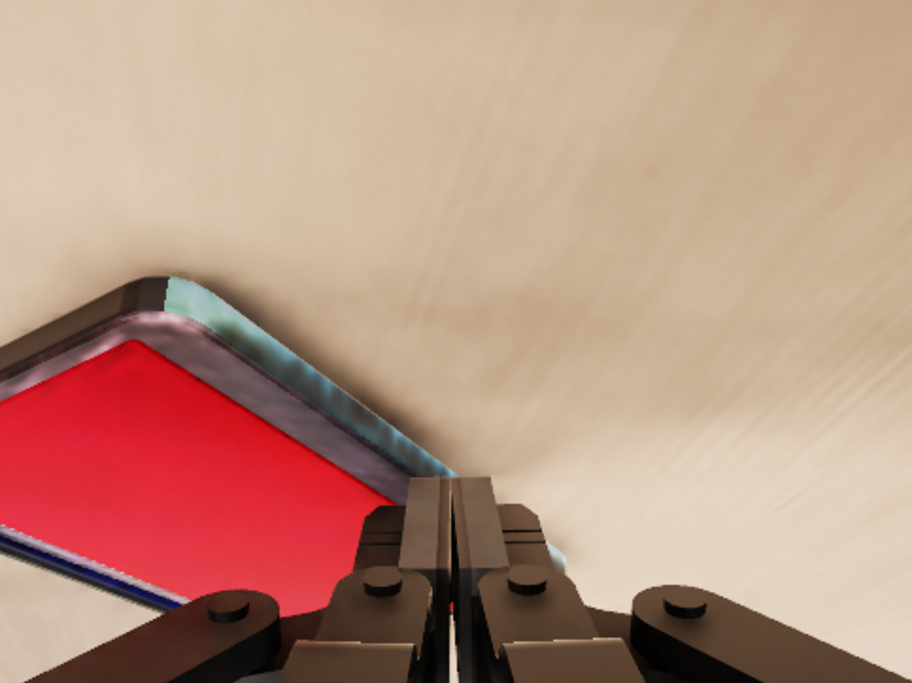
Input: Which direction, up or down in its own view, must the hand go to point right at the spot at pixel (822, 597)?
Output: down
Input: What's the camera's distance to the spot at pixel (208, 521) (mm)? Leave out the unit.
Output: 175
Input: How much farther forward along the gripper's axis is the spot at pixel (822, 597) than the fingertips (mm)? Leave out the unit.
Output: 70
